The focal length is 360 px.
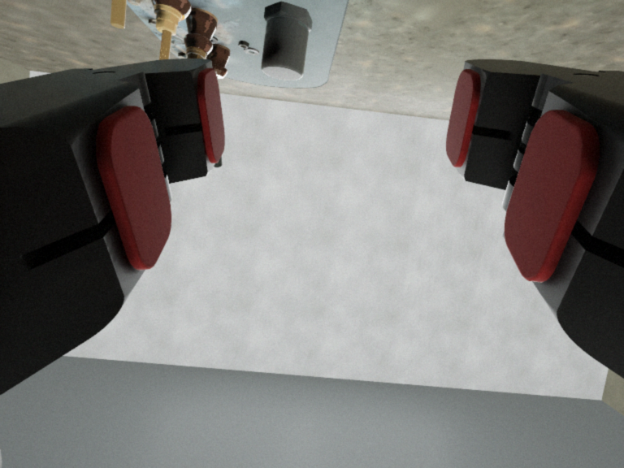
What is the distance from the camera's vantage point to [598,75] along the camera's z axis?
0.096 metres

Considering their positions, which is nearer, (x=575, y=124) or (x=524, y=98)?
(x=575, y=124)

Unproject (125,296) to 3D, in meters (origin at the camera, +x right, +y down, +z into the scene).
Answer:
(-0.039, 0.013, 0.075)

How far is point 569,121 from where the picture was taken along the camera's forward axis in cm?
6.7

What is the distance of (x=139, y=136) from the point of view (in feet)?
0.258

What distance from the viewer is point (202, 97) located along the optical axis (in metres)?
0.127

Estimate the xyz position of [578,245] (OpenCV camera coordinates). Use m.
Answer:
(0.048, 0.002, 0.065)

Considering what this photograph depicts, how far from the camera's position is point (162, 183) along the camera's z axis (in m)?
0.092

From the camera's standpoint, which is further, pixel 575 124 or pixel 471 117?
pixel 471 117

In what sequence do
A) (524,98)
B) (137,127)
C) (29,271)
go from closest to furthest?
(29,271) < (137,127) < (524,98)

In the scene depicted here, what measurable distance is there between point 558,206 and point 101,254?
0.286 feet

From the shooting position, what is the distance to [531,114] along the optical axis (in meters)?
0.113

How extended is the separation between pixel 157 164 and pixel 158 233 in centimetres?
1.7

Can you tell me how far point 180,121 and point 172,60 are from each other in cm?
4.4

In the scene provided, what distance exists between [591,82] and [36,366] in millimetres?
131

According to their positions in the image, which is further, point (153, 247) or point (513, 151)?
point (513, 151)

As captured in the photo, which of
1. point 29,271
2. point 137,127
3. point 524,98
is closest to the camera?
point 29,271

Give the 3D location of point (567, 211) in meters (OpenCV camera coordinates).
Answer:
(0.047, -0.004, 0.065)

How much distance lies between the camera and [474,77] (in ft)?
0.405

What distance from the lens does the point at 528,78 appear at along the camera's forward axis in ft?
0.360

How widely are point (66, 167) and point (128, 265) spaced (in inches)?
1.00

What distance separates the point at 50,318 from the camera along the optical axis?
0.063m
